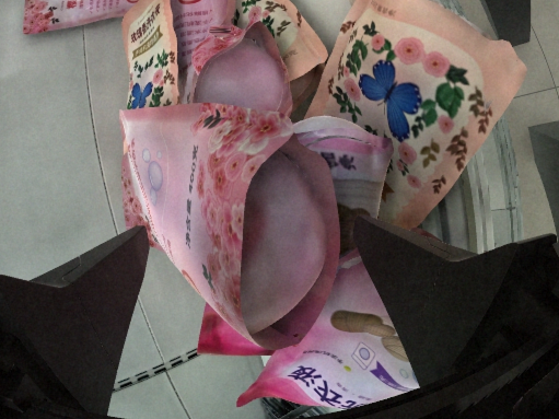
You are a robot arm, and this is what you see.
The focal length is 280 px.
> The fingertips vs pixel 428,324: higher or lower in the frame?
Higher
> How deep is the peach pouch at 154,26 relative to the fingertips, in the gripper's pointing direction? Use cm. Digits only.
15.5
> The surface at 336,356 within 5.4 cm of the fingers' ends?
No
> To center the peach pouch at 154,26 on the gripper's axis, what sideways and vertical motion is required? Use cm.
left 7.4, up 12.0
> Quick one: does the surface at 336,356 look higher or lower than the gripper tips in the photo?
Lower
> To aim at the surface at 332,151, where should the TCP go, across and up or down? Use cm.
right 3.5, up 3.1
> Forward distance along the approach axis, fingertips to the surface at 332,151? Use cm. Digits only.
1.6
